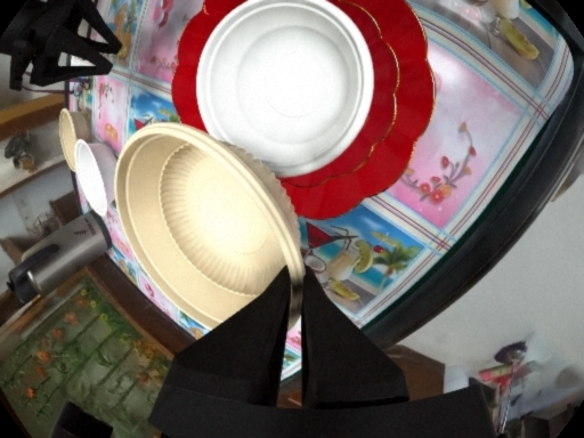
Check if the surface at x=153, y=267 is closer to camera than the white bowl at x=96, y=183.
Answer:
yes
Depth of the gray thermos flask at x=62, y=244 from the viewer in inches?
Answer:
15.1
Between the gray thermos flask at x=62, y=244 and the surface at x=359, y=83, how far is it in inches?
Answer:
26.6
